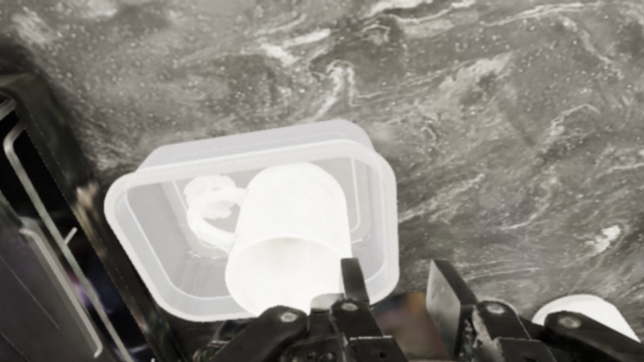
Relative to my fingertips, how far to the side is point (306, 19)? Tell me briefly.
Answer:
From here, 3.7 centimetres left.
Up or down, going by the wrist camera, to point the end effector at point (306, 19)? Tell me briefly.
Answer:
Direction: up.
In the direction the gripper is pointing, how far off is point (306, 19)? Tell me briefly.
Answer:
Roughly 12.2 centimetres ahead of the tips.
